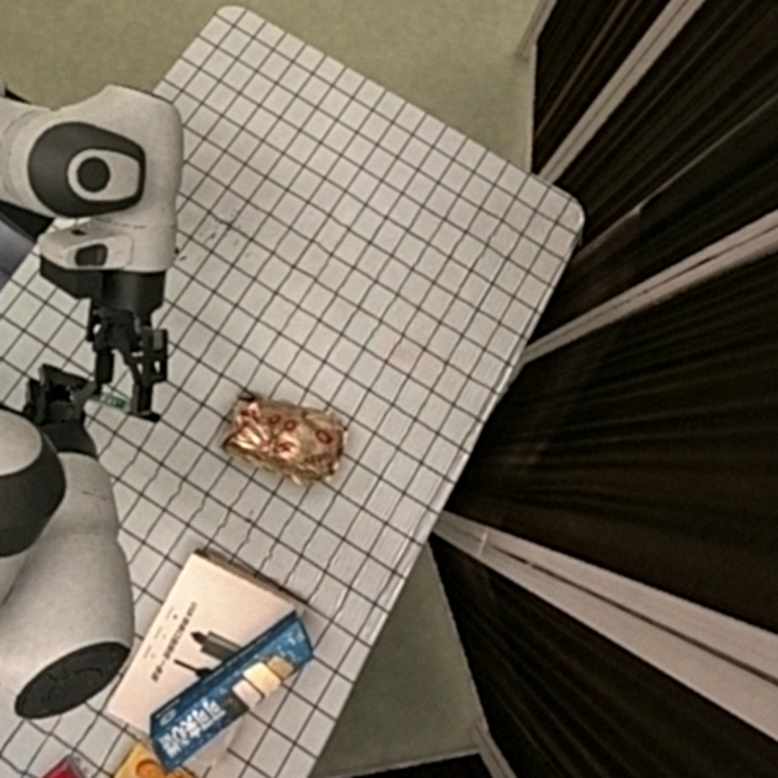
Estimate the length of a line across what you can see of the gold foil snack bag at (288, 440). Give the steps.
True size ≈ 15.9 cm
Edges: (231, 422), (340, 457)
Size in the image = √((340 − 231)² + (457 − 422)²) = 114 px
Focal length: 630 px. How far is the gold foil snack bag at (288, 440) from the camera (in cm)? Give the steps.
Distance = focal length × true size ÷ size in the image = 630 × 15.9 ÷ 114 = 87.9 cm
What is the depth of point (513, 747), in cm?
114.9
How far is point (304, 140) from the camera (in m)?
1.004
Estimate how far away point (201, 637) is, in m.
0.788
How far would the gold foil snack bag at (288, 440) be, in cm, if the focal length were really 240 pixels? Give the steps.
Distance = focal length × true size ÷ size in the image = 240 × 15.9 ÷ 114 = 33.5 cm
